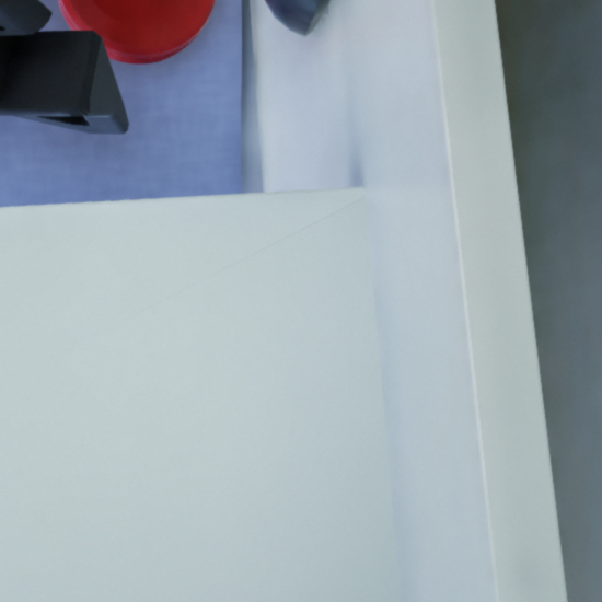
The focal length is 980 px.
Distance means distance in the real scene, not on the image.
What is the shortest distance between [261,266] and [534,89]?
16.1 centimetres

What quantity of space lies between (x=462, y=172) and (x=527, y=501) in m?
0.050

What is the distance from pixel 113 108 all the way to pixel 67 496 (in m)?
0.118

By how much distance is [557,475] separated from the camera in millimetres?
316

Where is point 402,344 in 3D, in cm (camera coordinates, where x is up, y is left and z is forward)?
(-0.8, -1.8, 18.2)

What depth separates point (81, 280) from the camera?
0.611ft

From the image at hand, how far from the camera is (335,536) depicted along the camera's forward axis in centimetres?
19.2

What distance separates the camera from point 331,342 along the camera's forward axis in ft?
0.642

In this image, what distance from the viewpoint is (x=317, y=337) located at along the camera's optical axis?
0.195 meters

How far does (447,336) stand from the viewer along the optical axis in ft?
0.522

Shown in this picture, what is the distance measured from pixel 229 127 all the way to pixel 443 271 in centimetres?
17.4

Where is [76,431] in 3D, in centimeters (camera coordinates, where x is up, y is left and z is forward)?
(-2.4, 4.2, 18.3)

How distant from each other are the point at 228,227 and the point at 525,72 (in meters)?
0.168

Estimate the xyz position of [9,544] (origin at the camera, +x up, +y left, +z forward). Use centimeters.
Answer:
(-4.4, 5.3, 17.9)

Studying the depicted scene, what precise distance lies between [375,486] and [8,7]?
122 millimetres

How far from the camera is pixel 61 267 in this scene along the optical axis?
186 mm

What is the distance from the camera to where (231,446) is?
18.9cm

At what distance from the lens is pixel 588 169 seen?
0.286m
